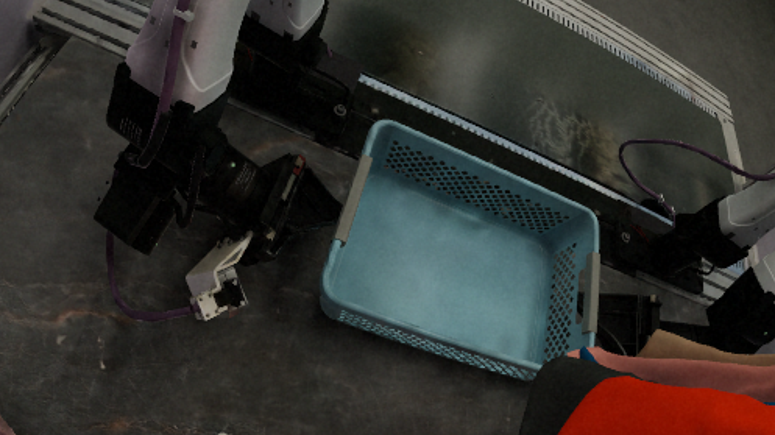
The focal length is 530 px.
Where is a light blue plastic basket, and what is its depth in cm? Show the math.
Position in the image: (467, 293)
Edges: (441, 356), (503, 170)
Size in the image = sqrt((503 - 441)^2 + (356 - 170)^2) = 196 px
Actual size: about 21.9 cm
Depth = focal length * actual size / size in the image = 530 * 21.9 / 196 = 59.2 cm
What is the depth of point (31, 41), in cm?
63.1
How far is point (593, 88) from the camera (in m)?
0.866
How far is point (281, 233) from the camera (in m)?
0.477
